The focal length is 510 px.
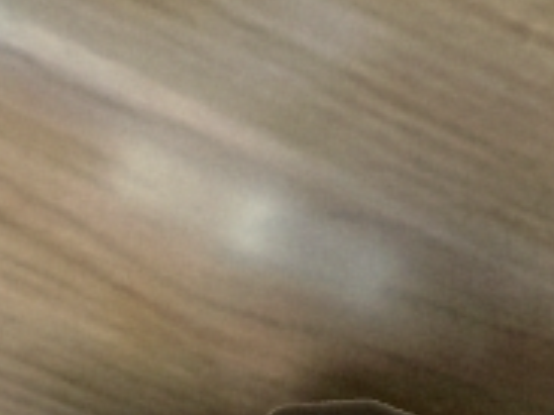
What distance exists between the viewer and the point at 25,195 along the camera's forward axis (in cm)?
13.4

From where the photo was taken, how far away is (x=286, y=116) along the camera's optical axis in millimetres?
121

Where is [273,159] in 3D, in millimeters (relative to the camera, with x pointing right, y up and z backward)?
(1, 10, -122)

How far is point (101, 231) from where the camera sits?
0.429 ft

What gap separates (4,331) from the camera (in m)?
0.136

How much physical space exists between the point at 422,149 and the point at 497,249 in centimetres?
3.0

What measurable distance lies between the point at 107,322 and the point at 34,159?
4.2 cm

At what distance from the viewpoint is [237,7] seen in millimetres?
123

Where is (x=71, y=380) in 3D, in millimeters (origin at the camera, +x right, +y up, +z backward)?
(-49, -44, -134)

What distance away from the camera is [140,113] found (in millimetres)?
128

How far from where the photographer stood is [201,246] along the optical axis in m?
0.126

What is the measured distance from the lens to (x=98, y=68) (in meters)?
0.129

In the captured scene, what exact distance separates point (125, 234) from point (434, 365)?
8.1 cm

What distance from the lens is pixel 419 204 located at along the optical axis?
0.381ft

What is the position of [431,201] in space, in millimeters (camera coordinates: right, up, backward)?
(38, 1, -116)
